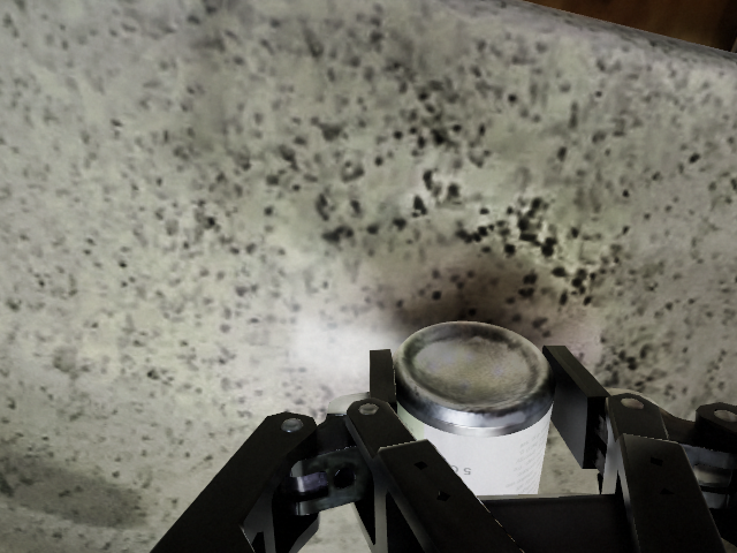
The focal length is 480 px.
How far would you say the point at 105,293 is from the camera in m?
0.190

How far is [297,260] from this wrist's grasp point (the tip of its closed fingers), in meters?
0.074

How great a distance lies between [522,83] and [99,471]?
240 mm

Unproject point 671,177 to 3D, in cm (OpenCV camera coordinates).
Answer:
(11.0, -3.6, 17.6)

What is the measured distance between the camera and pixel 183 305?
0.631ft

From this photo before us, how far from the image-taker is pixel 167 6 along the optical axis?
156 mm

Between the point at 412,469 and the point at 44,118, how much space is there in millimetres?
170

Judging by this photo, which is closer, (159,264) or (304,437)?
(304,437)

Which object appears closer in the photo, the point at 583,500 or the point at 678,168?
the point at 583,500

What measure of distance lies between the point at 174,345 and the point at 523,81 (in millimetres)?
166

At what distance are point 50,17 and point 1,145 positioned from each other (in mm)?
48

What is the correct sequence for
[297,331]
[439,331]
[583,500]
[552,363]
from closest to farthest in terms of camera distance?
[583,500], [552,363], [439,331], [297,331]

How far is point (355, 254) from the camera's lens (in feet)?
0.608

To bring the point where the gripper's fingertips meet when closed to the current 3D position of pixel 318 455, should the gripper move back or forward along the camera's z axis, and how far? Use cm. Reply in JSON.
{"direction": "back", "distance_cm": 5.7}

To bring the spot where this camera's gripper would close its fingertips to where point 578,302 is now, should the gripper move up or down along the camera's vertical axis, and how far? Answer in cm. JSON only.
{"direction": "up", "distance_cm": 2.2}

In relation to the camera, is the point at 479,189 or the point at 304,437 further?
the point at 479,189

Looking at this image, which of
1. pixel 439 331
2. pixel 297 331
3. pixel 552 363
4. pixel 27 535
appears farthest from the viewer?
pixel 27 535

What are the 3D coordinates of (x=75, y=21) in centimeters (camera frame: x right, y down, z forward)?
(-9.6, -8.3, 15.8)

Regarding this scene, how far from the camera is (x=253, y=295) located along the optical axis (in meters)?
0.191

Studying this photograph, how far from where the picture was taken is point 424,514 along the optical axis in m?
0.079

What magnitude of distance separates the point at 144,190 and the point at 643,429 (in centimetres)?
17.2

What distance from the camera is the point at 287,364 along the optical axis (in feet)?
0.662

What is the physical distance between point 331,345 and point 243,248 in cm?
5.3

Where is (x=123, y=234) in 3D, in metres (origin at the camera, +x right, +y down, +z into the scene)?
(-0.092, -0.016, 0.182)

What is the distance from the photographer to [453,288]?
0.190 meters

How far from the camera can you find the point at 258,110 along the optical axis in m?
0.167

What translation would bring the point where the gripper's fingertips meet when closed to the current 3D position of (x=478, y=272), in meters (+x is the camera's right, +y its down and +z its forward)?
(0.010, -0.034, 0.020)
